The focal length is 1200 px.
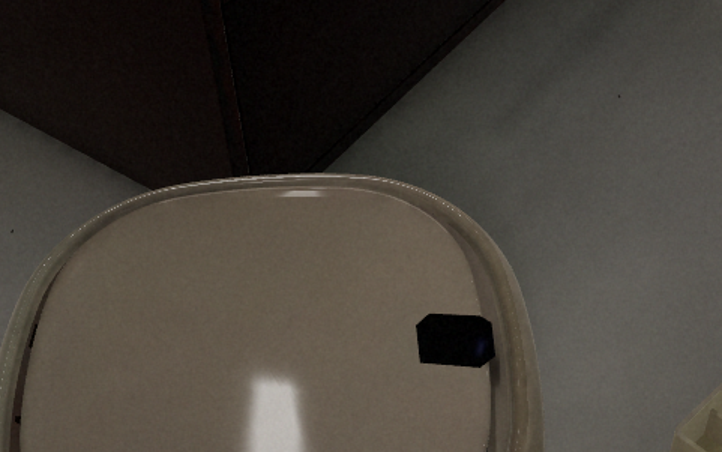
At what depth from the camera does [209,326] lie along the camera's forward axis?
0.294 meters

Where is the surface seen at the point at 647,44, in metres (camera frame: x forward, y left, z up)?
(0.584, -0.140, 0.089)

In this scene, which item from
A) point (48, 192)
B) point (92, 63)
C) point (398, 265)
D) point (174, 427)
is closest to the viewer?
point (174, 427)

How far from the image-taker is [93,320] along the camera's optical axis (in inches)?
11.73

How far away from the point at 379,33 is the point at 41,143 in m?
0.168

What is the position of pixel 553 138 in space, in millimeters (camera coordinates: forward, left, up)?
(541, -87, 39)

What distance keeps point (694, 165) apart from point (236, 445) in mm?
317

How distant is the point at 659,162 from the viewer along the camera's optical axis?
1.727 feet

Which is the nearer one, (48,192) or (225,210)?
(225,210)

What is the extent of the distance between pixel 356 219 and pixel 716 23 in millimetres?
341

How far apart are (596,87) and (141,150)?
21.4 centimetres

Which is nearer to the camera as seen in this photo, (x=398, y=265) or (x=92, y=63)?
(x=398, y=265)

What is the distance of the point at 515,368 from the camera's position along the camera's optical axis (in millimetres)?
283

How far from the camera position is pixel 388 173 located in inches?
20.94

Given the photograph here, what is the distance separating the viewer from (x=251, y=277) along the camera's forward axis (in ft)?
1.000

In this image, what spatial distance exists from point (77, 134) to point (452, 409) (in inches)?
12.48

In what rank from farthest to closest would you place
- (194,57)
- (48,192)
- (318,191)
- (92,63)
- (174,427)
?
(48,192), (92,63), (194,57), (318,191), (174,427)

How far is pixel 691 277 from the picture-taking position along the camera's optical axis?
0.480m

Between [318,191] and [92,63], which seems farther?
[92,63]

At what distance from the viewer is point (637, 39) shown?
0.587 metres

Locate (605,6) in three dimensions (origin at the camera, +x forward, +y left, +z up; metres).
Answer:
(0.607, -0.124, 0.111)

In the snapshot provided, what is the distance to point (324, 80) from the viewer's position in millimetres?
504

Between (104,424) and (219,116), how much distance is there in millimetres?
201
